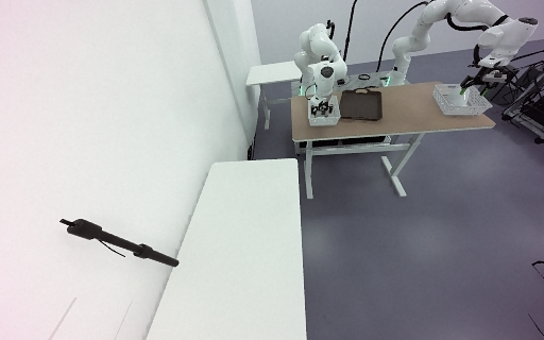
Q: What's farther from the viewpoint: the white basket at [472, 111] or the spot at pixel [40, 13]? Format: JSON
A: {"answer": "white basket at [472, 111]"}
Q: depth of the dark brown tray at [371, 100]
Answer in centimeters. Format: JSON
A: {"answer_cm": 132.5}
Q: Estimate, in the real 3D scene, the distance from the dark brown tray at [371, 100] to the white basket at [472, 111]. Answer in centimeters. Format: JSON
A: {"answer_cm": 56.6}
Q: Which has the lower depth value, the spot at pixel [522, 39] or the spot at pixel [309, 164]? Format: JSON
A: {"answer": "spot at pixel [522, 39]"}
Q: Could you estimate how far the spot at pixel [391, 327] is from the camera? Answer in centimeters. Format: JSON
A: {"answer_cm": 113.2}
